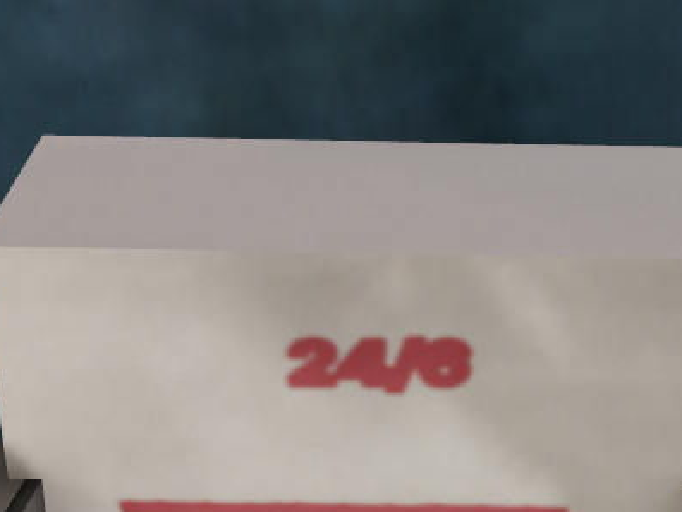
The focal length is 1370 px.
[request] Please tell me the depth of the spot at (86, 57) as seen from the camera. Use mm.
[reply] 218 mm
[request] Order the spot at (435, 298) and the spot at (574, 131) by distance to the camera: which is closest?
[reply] The spot at (435, 298)
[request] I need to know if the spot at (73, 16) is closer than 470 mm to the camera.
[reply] Yes
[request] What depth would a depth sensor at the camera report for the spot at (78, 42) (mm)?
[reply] 217 mm
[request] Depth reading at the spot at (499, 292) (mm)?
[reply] 121 mm
